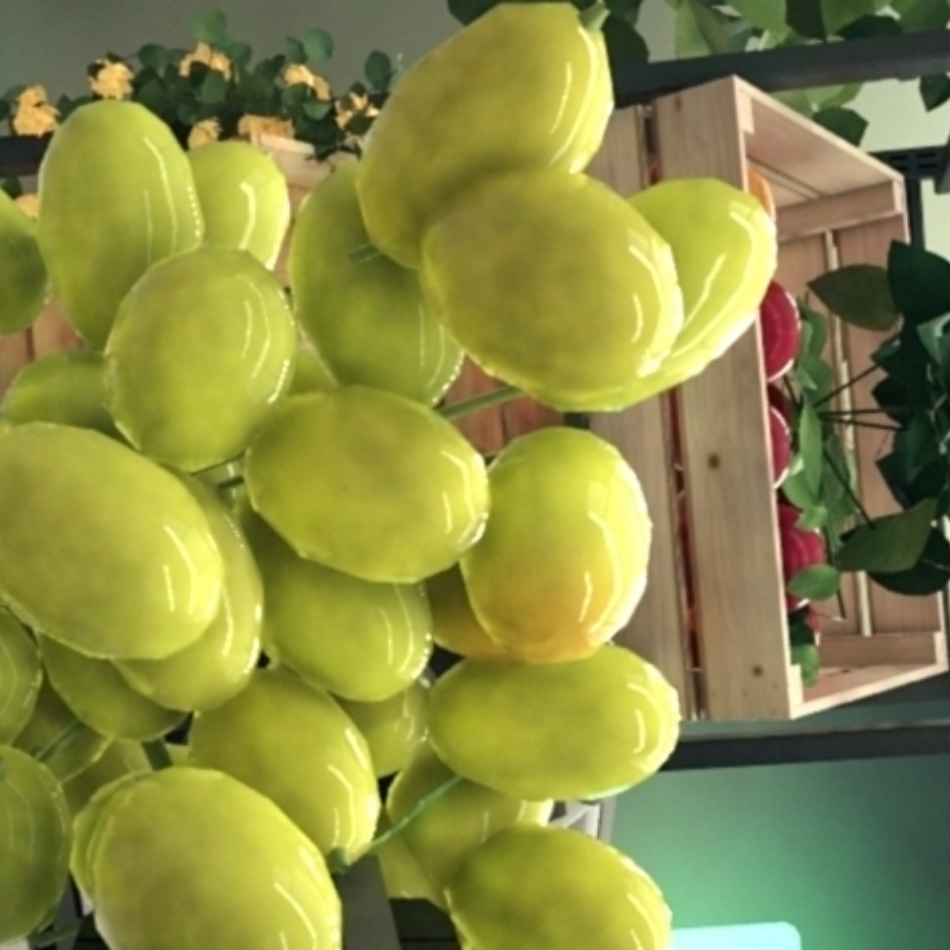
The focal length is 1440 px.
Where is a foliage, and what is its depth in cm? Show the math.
Position in the image: (948, 412)
Endpoints: (918, 595), (936, 253)
Span in pixels = √((936 - 918)² + (595 - 253)²) = 342 px
True span ≈ 25.8 cm
Distance from the camera = focal length × true span / span in pixels = 1440 × 25.8 / 342 = 108.6 cm
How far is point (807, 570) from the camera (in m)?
0.96
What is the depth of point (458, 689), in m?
0.16
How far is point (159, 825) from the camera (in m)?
0.12
